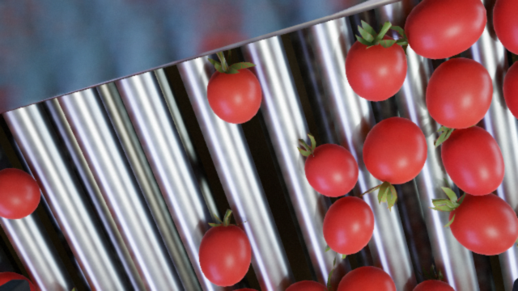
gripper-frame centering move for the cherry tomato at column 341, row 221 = 3.4 cm to the right; 8.3 cm down
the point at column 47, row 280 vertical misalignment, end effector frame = 14.5 cm down
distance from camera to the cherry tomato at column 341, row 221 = 28.6 cm
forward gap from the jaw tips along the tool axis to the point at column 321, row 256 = 16.6 cm
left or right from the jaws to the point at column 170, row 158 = Left
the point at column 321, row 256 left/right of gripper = Right
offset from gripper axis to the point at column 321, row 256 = 2.8 cm to the right; 11.7 cm down
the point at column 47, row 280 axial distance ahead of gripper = 18.0 cm
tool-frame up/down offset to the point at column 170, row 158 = 6.5 cm down
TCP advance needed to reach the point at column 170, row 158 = 17.7 cm
